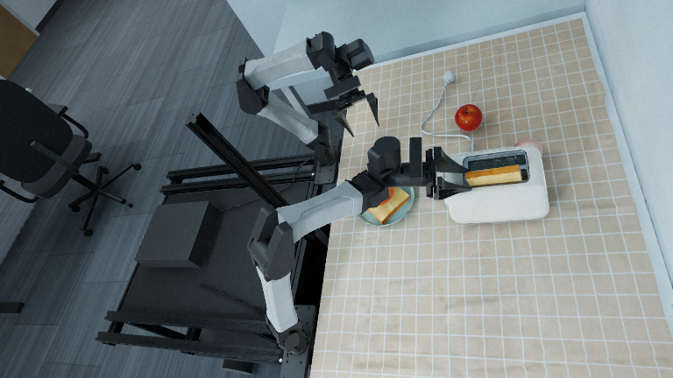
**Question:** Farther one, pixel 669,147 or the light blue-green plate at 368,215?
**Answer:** Looks like the light blue-green plate at 368,215.

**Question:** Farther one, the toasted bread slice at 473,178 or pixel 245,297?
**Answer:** Looks like pixel 245,297.

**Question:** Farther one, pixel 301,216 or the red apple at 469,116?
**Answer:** Looks like the red apple at 469,116.

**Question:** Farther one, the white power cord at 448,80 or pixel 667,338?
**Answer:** Looks like the white power cord at 448,80.

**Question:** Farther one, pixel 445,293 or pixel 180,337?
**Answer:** Looks like pixel 180,337.

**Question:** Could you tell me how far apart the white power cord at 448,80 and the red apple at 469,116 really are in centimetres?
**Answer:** It's about 21.9 centimeters.

